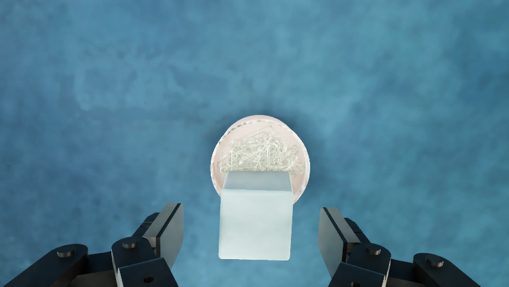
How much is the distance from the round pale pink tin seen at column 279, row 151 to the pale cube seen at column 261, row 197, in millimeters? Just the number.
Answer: 40
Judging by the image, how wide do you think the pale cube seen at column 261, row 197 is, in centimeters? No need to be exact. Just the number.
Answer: 4
